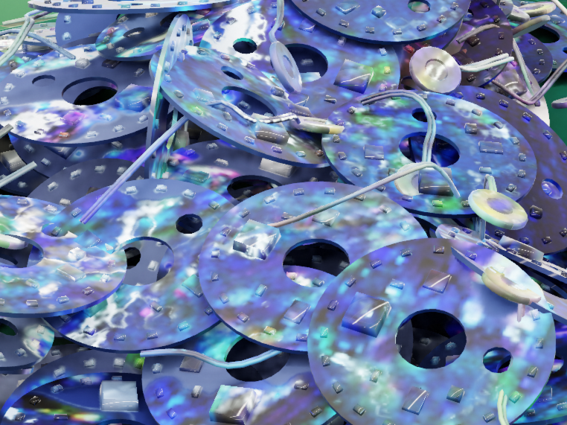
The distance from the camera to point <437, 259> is four hundred thirty millimetres.
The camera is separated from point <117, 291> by four hundred forty-one millimetres.
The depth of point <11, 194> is five hundred eighty-five millimetres.
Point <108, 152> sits five hundred forty-five millimetres from the camera.
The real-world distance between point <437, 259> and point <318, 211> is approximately thirty-one millimetres.
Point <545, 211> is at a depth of four hundred ninety-six millimetres.
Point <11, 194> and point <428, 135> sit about one hundred sixty-four millimetres from each other.
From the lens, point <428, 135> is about four hundred seventy-four millimetres away.
